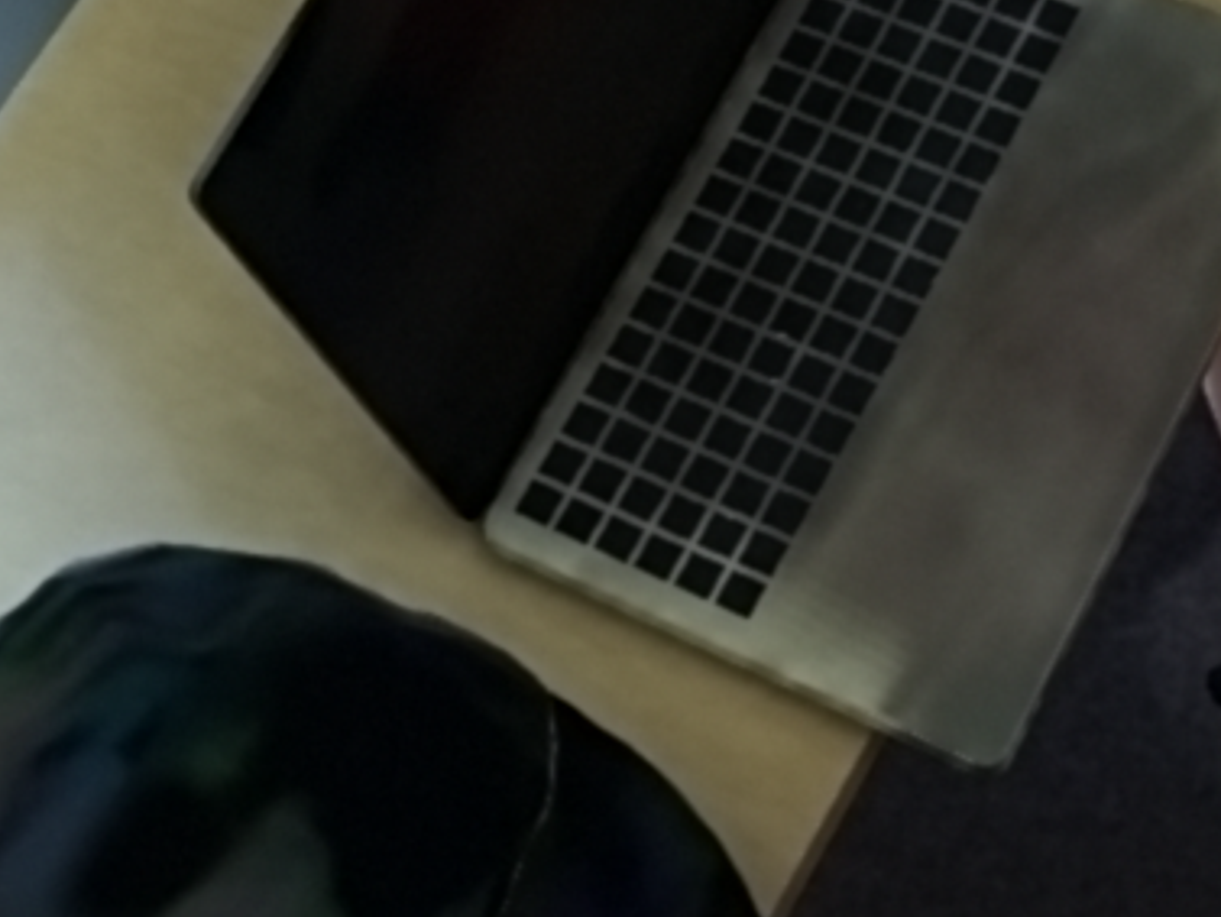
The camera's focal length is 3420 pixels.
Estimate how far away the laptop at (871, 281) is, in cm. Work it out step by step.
Real span ≈ 22.3 cm
Edge pixels: (679, 184), (1175, 435)
Span in the image = √((1175 − 679)² + (435 − 184)²) = 556 px
Depth = focal length × real span / span in the image = 3420 × 22.3 / 556 = 137.2 cm
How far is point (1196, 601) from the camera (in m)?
2.08
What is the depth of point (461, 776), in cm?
116.6
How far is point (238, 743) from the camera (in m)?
1.17
